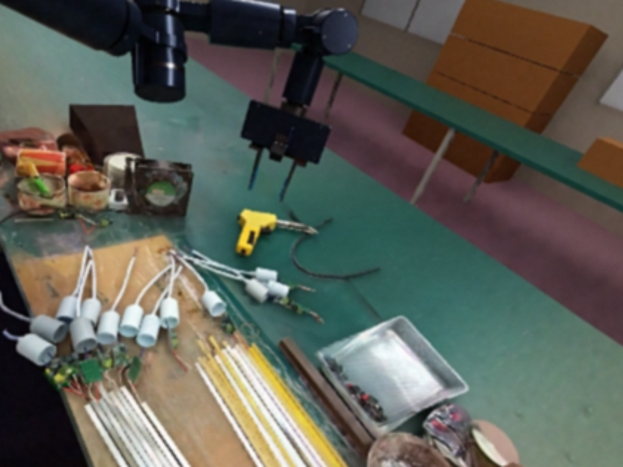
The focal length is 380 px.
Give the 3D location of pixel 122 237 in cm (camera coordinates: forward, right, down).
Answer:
(72.7, -37.9, 0.6)

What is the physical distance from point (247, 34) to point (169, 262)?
429mm

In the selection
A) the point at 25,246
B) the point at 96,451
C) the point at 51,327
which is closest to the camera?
the point at 96,451

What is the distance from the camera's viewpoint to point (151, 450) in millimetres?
454

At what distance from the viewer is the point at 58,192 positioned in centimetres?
69.4

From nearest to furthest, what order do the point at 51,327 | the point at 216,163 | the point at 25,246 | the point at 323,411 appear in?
1. the point at 51,327
2. the point at 323,411
3. the point at 25,246
4. the point at 216,163

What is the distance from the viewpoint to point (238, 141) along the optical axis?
128.7 centimetres

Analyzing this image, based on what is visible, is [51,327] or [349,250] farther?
[349,250]

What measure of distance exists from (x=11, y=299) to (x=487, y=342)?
1.092m

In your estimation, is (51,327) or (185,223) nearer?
(51,327)

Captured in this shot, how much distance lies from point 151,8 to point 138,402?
54.6 cm

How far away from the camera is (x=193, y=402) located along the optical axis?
20.52 inches

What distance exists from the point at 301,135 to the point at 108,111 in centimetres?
63.1

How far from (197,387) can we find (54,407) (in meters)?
0.406

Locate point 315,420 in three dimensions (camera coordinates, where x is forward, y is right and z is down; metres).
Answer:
(0.568, 0.003, 0.271)

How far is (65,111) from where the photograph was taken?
1064 millimetres

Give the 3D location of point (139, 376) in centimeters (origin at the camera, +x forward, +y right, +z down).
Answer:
(52.3, -24.3, 20.0)

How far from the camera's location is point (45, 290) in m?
0.575

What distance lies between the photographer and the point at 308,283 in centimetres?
80.7

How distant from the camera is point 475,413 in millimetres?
688

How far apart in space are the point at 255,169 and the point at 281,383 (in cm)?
40.0

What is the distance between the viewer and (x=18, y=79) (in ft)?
3.729

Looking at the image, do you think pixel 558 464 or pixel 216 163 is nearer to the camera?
pixel 558 464
